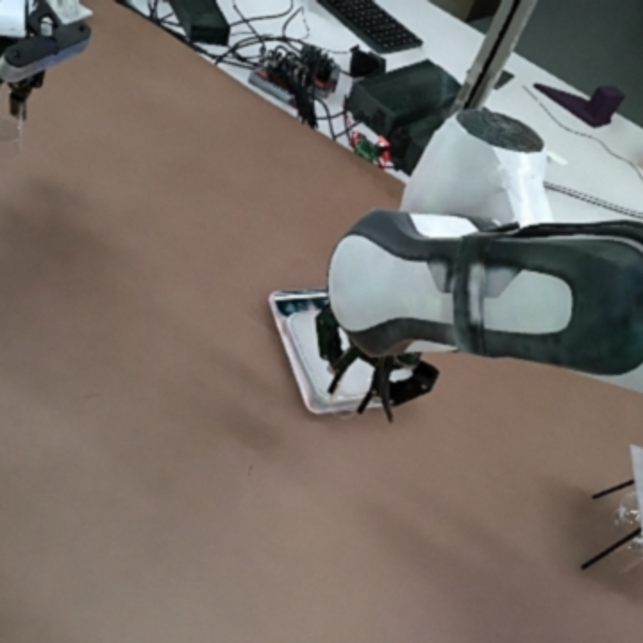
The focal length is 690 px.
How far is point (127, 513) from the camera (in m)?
0.730
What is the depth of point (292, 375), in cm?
90.8
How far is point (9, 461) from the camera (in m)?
0.726
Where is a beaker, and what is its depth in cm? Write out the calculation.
Pixel: (6, 113)
Edges: (1, 158), (3, 91)
Apparent size = sqrt((3 - 1)^2 + (158 - 91)^2) = 67 px
True size: about 8.7 cm
Distance from the camera = focal length * true size / apparent size = 690 * 8.7 / 67 = 89.6 cm
